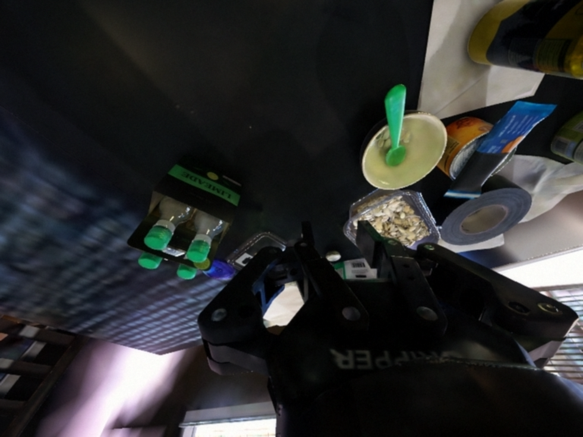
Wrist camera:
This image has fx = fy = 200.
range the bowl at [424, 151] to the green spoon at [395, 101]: 14 cm
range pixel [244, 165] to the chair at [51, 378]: 150 cm
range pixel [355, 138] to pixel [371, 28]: 13 cm
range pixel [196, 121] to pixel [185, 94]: 4 cm
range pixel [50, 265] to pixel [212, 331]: 80 cm
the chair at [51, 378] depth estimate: 97 cm
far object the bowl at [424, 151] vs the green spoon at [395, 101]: the bowl
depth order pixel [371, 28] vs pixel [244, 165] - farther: pixel [244, 165]
